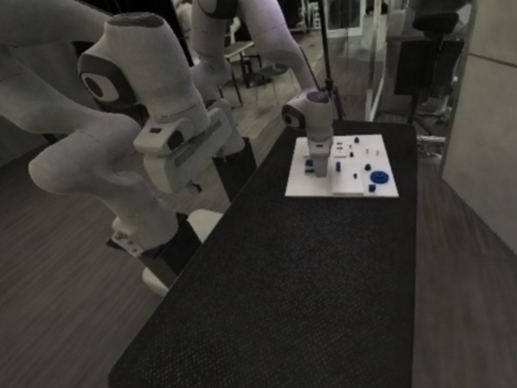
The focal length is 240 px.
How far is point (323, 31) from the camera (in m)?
1.083
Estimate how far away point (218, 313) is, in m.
0.598
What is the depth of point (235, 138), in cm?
110.2
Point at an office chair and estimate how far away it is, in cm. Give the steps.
Location: (418, 73)
Endpoints: (398, 58), (451, 77)
Apparent span = sqrt((451 - 398)**2 + (77 - 58)**2) = 56 px
Actual span ~ 43.6 cm
Distance = focal length * actual span / apparent span = 240 * 43.6 / 56 = 186.9 cm
